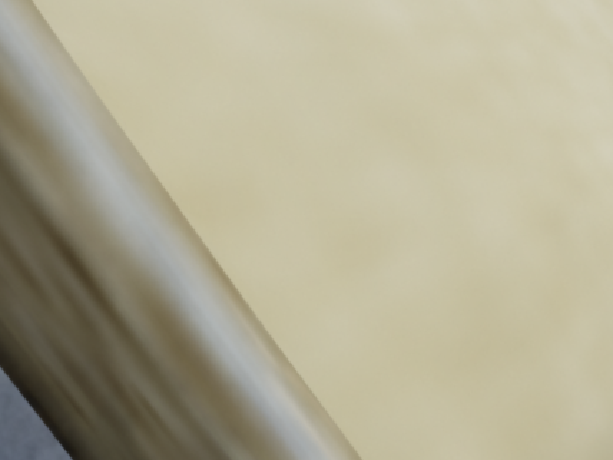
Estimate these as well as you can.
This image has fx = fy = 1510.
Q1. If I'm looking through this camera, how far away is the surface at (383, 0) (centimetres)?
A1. Close to 9.1 centimetres.

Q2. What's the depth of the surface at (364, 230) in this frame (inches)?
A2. It's about 2.6 inches away.

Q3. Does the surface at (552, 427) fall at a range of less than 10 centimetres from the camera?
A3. Yep.

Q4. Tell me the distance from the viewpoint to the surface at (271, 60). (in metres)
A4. 0.068 metres.

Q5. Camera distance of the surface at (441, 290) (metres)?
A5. Somewhere near 0.072 metres.

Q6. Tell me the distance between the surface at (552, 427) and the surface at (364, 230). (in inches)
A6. Looks like 0.6 inches.

